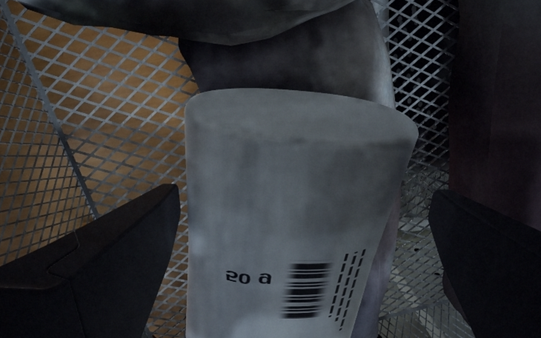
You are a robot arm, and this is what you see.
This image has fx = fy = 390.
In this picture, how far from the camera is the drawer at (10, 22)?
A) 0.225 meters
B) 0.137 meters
B)
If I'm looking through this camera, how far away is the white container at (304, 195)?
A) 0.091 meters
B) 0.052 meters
A)
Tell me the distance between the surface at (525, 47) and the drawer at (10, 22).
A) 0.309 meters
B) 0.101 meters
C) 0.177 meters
C)
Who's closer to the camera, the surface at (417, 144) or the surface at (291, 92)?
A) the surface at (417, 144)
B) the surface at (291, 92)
B)
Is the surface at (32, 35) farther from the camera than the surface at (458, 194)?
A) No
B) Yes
B)
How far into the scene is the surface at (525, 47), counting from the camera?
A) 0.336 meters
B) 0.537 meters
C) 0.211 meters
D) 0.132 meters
D)
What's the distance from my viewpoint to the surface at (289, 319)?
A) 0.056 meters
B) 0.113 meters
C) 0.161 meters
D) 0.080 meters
B)
